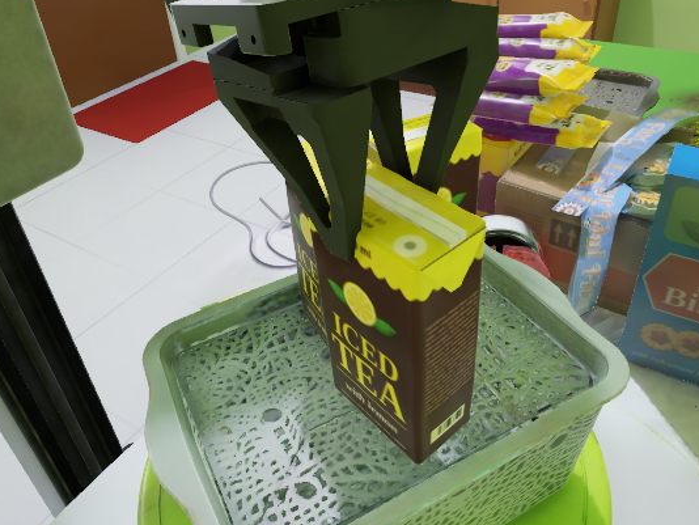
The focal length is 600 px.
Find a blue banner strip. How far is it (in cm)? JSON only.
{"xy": [604, 203], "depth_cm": 57.8}
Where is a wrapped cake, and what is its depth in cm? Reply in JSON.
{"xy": [560, 104], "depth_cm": 62.0}
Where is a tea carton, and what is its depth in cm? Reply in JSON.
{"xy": [412, 356], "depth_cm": 23.1}
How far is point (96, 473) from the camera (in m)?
0.85
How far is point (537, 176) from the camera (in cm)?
63.7
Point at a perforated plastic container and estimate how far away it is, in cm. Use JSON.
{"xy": [512, 289], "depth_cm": 40.4}
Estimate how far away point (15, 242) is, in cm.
64.7
